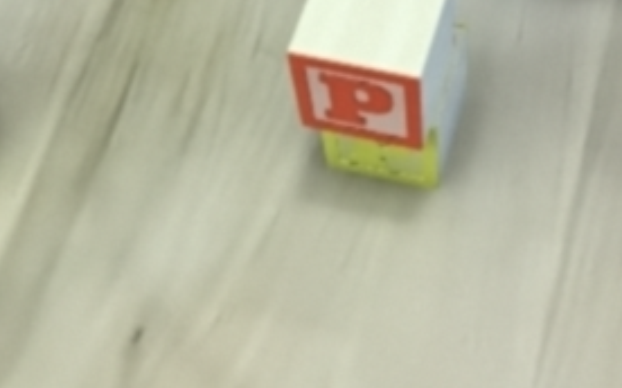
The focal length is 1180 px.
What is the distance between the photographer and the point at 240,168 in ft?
1.00

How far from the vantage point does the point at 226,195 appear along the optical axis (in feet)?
0.99

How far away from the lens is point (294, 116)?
311 mm

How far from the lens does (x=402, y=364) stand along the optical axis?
275 mm

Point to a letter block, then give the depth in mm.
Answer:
(359, 10), 252 mm

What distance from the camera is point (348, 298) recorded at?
0.932ft

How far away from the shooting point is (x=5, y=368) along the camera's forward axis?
285mm

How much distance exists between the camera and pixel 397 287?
284 mm

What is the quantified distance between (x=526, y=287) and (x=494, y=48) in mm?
70

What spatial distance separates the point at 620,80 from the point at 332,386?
0.11 meters

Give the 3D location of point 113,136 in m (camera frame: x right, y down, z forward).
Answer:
(-0.052, -0.015, 0.313)

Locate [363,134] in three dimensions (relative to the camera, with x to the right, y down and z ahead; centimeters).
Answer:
(1.2, -1.4, 26.8)

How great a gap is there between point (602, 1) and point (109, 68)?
135 millimetres

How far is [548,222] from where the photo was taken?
28.8 cm
